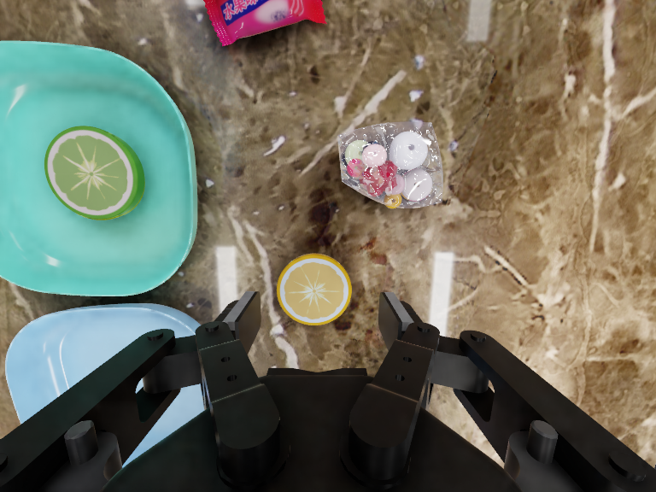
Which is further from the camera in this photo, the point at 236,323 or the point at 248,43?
the point at 248,43

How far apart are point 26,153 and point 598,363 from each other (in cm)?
41.8

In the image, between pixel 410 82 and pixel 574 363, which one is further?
pixel 574 363

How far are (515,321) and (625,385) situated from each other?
0.364 feet

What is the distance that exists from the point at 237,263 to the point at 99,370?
105mm

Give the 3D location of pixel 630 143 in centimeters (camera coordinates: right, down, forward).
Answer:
(19.5, -6.6, 17.2)

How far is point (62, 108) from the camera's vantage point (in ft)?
0.515

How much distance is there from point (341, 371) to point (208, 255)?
13.3 cm

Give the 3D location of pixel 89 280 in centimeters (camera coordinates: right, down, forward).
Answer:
(-15.2, 2.2, 17.1)

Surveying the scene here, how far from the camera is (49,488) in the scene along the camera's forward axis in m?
0.056

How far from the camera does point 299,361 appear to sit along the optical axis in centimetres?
19.9

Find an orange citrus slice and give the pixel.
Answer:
(312, 284)

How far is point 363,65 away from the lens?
15.9cm

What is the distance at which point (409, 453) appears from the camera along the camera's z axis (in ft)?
0.184

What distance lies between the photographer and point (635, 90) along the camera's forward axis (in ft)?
0.544

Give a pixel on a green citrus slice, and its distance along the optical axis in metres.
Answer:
(100, 164), 0.148 metres

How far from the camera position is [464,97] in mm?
164

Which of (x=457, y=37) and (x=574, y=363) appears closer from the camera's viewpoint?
(x=457, y=37)

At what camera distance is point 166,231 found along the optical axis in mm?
173
